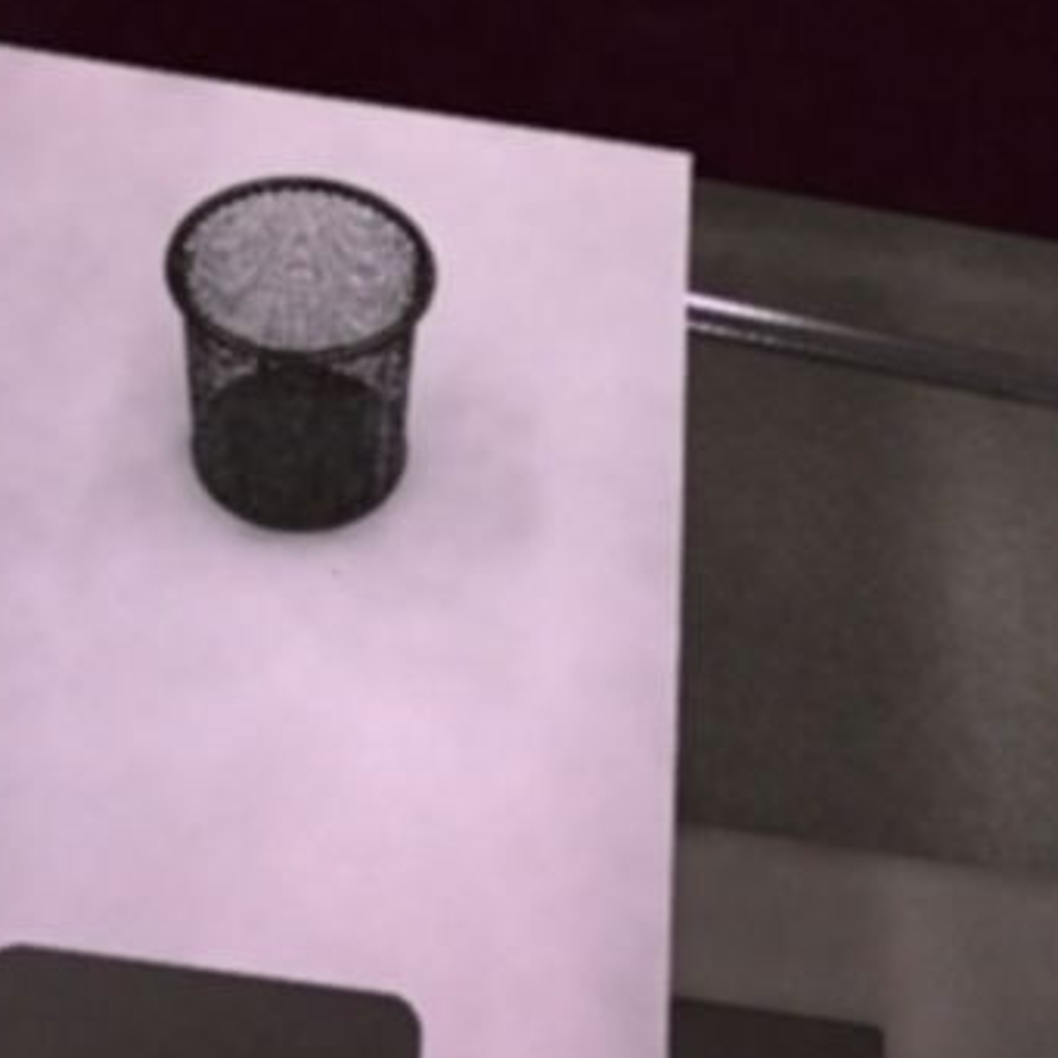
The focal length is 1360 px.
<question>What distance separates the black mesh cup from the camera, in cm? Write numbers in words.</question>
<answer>fifty-two centimetres</answer>
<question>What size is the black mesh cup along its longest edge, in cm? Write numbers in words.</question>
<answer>thirteen centimetres</answer>
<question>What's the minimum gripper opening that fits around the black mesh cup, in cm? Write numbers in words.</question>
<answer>eight centimetres</answer>
